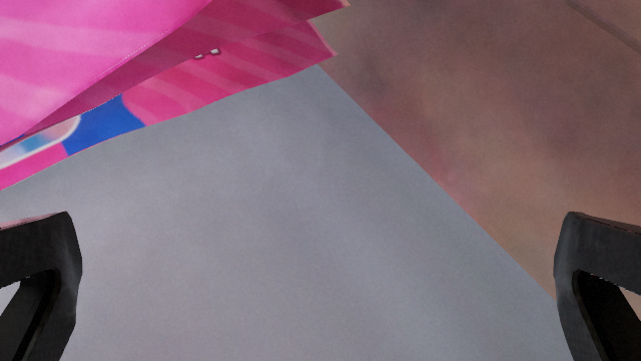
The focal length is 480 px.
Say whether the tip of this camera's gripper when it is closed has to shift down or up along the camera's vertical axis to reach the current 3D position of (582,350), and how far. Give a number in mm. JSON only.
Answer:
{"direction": "down", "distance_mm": 17}

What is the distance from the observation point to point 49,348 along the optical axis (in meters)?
0.08

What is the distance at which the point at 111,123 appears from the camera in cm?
18.5

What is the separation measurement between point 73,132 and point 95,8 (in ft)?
0.29

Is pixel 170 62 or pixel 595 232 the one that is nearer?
pixel 595 232

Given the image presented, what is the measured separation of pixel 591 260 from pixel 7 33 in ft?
0.41

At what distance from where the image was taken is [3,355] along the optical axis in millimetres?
78

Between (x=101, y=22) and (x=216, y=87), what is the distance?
0.11 metres

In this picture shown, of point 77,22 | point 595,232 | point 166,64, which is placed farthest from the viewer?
point 166,64

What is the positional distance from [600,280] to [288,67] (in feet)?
0.59

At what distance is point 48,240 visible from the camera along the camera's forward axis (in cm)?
8.5

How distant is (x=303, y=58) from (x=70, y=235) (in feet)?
0.56

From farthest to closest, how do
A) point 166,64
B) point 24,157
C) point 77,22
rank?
point 24,157, point 166,64, point 77,22

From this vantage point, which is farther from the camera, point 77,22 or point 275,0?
point 275,0

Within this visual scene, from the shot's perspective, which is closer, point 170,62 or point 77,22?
point 77,22

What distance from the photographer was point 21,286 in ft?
0.29

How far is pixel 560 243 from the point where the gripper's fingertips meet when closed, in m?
0.05

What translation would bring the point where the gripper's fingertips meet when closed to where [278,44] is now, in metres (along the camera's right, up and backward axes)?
(-0.019, 0.080, -0.144)

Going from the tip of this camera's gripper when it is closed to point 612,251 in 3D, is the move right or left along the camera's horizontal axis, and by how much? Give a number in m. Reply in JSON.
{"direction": "right", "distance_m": 0.048}

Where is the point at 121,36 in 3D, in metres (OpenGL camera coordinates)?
(-0.040, 0.029, -0.096)

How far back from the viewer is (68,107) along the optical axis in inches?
5.29

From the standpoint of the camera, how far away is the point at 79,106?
0.14m

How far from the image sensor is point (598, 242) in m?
0.08

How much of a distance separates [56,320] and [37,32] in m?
0.06

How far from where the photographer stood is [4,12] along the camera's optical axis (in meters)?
0.11

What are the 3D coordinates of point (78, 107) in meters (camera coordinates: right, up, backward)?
(-0.068, 0.020, -0.136)

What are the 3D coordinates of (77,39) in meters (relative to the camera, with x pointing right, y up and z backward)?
(-0.050, 0.029, -0.099)
